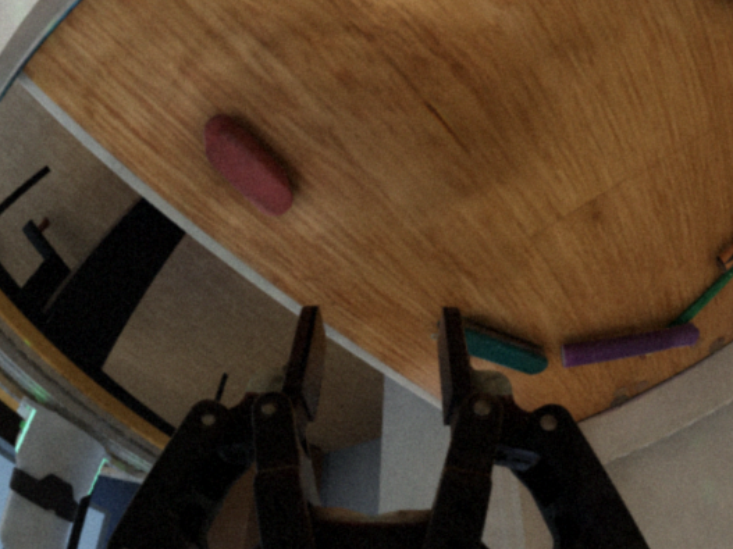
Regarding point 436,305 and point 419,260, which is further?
point 436,305

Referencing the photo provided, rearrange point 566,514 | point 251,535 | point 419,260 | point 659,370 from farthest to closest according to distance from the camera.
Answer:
1. point 251,535
2. point 659,370
3. point 419,260
4. point 566,514

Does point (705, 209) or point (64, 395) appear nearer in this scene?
point (705, 209)

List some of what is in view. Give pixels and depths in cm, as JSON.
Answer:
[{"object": "teal pocket knife", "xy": [519, 348], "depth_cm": 22.7}, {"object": "purple marker", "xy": [650, 343], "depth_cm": 20.7}]

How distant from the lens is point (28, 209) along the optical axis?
1070 mm

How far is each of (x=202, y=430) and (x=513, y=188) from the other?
0.167 m

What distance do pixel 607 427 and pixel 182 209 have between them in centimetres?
41.5

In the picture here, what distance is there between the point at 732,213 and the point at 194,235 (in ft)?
1.147

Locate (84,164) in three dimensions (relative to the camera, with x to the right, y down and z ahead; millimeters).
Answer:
(-960, -375, 950)

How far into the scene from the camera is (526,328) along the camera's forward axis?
23.3cm

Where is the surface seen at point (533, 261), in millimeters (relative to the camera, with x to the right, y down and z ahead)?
(96, -8, 196)

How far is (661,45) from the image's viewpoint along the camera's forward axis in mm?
106

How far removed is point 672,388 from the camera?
26.3cm

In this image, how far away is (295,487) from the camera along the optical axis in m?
0.072

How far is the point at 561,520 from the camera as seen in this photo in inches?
3.04

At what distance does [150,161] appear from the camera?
0.170 metres

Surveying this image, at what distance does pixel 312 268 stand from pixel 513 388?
199mm

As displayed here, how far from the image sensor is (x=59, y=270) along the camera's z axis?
1.116 meters
